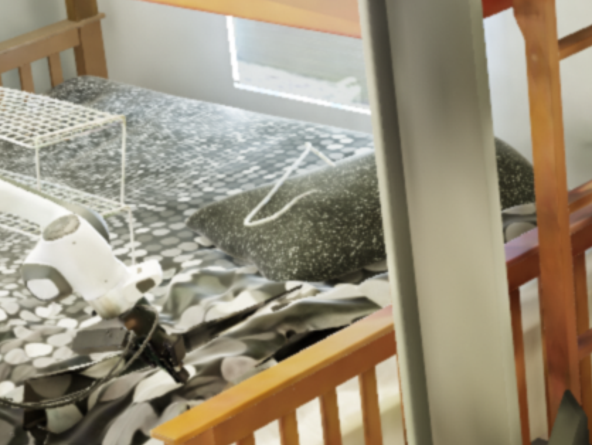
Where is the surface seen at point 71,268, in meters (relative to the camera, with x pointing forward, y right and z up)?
(3.634, -0.369, -0.076)

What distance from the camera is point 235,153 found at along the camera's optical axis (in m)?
5.185

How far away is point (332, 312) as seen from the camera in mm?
3970

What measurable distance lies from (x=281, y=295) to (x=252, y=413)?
0.520m

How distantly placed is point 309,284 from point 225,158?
0.883 meters

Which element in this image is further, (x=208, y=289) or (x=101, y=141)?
(x=101, y=141)

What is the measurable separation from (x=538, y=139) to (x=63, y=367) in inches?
38.64

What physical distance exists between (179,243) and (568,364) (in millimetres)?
971

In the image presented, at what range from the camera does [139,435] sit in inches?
145.61

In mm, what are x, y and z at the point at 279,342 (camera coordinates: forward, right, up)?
(3921, -29, -212)

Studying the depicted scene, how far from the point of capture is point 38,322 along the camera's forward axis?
4389 millimetres

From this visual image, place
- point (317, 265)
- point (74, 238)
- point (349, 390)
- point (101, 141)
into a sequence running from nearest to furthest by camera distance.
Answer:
point (74, 238) → point (349, 390) → point (317, 265) → point (101, 141)

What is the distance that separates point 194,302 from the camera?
4338mm

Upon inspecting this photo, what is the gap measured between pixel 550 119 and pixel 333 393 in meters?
0.637

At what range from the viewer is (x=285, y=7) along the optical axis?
3.893 m

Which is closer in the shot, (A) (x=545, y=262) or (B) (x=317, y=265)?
(A) (x=545, y=262)

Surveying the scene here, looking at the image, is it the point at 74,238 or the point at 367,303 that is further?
the point at 367,303

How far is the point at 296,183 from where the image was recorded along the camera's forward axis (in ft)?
15.101

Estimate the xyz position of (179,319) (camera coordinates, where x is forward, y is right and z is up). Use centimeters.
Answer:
(431.5, -22.8, -19.0)

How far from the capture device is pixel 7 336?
430.6 cm

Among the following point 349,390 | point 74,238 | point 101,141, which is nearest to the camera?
point 74,238

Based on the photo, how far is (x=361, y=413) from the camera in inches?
152.92

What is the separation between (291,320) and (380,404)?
0.220 metres
